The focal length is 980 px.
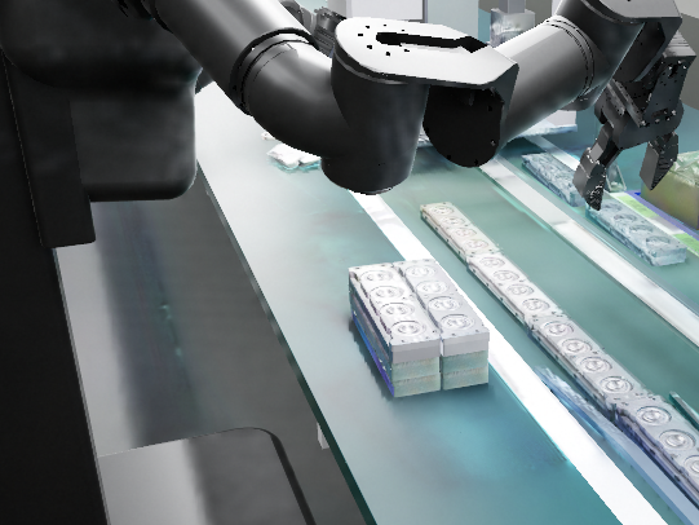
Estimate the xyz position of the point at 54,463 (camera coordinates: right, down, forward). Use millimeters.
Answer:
(-377, 261, 1304)

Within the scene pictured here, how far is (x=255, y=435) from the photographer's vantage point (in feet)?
5.754

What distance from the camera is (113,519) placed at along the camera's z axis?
156.2cm

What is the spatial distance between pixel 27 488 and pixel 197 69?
59.2cm

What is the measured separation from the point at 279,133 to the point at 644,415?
1.563 feet

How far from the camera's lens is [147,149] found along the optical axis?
3.804 ft

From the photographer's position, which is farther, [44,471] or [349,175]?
[44,471]

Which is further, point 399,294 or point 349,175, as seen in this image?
point 399,294

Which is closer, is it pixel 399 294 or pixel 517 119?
pixel 517 119

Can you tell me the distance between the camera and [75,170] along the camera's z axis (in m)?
1.147

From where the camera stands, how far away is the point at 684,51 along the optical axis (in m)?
0.933

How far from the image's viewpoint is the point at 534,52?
2.735 feet

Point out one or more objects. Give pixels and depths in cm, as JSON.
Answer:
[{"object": "long metal block", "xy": [523, 299], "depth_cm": 122.5}, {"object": "grey metal block", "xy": [542, 171], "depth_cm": 165.9}]

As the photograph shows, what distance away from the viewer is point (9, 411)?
49.57 inches

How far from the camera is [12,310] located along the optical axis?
1211mm

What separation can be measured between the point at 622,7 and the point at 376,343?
448mm

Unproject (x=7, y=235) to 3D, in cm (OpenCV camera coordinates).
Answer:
(-38.6, -2.8, 117.5)

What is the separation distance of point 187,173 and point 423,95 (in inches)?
19.82
